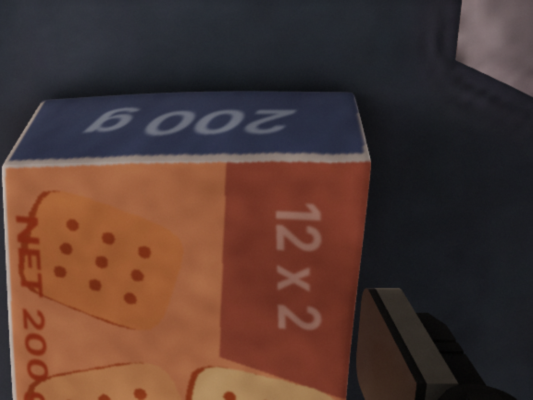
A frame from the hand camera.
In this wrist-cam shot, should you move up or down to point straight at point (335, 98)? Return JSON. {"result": "up"}
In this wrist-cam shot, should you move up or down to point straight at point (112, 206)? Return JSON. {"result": "up"}
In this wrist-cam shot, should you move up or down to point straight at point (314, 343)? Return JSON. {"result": "down"}
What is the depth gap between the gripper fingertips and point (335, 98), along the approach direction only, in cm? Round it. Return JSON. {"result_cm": 5}
